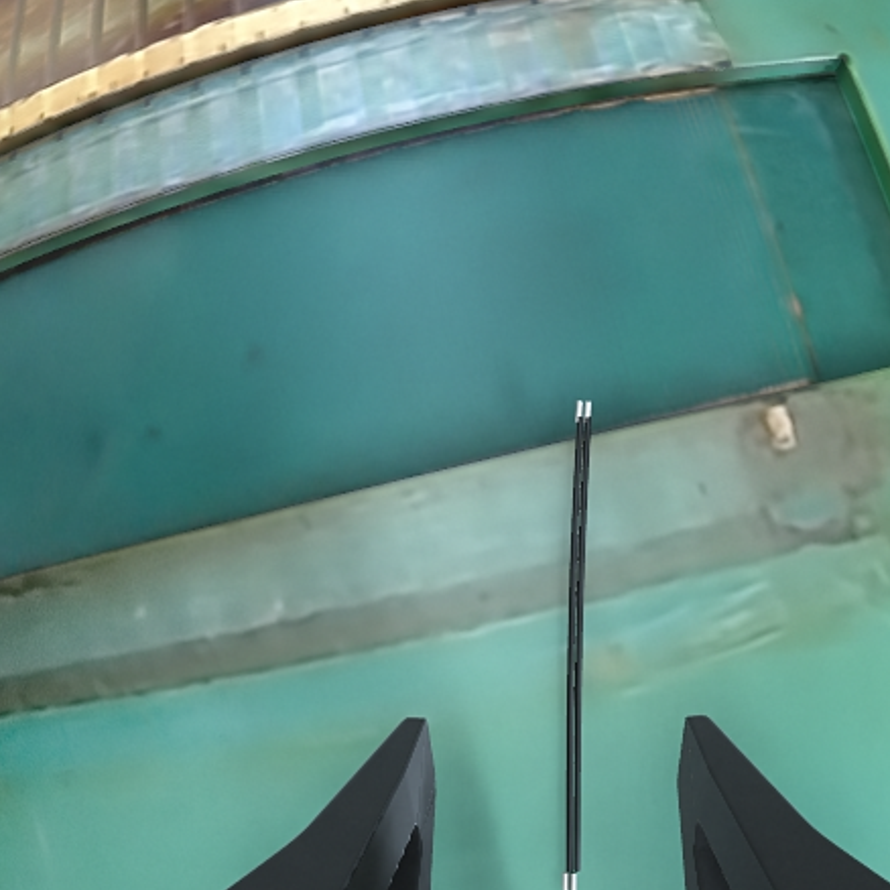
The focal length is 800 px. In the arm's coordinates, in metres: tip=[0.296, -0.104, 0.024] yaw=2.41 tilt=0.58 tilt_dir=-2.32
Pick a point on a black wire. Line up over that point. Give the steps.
Black wire: at (582, 482)
Going straight down, the gripper lands at: (554, 718)
Offset right in the picture ≈ 0.005 m
Offset up in the picture ≈ 0.041 m
Picture right, in the arm's axes = (cos(yaw), sin(yaw)) = (cos(2.41), sin(2.41)) = (-0.744, 0.668)
Picture up, in the arm's axes = (-sin(yaw), cos(yaw)) = (-0.668, -0.744)
Move = offset right × picture right + offset up × picture up = 0.005 × (-0.744, 0.668) + 0.041 × (-0.668, -0.744) = (-0.031, -0.027) m
New position = tip + move = (0.296, -0.104) + (-0.031, -0.027) = (0.265, -0.131) m
Length of the move = √((-0.031)² + (-0.027)²) = 0.041 m
Lined up to begin with (within 0.02 m)? 0.041 ≥ 0.02, so no
